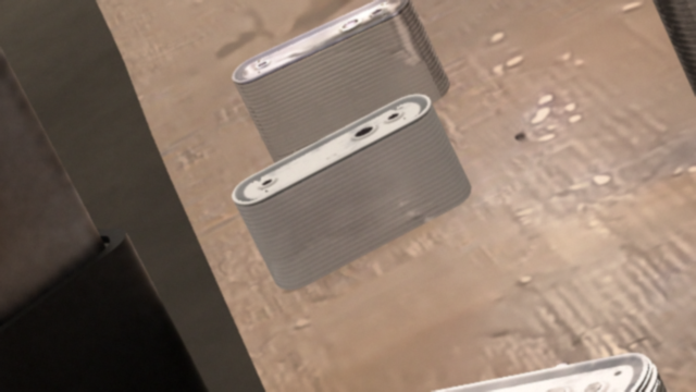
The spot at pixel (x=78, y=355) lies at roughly 118 centimeters from the camera.
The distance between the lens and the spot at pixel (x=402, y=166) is 117 centimeters.
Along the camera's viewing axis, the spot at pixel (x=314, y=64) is 132 centimeters out.
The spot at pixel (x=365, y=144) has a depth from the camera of 116 centimeters.
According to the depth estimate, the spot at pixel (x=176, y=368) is 121 centimeters from the camera.
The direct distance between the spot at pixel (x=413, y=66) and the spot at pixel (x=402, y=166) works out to 16 centimeters.
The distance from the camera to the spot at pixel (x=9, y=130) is 117 centimeters.
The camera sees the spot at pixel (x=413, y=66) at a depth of 132 centimeters.
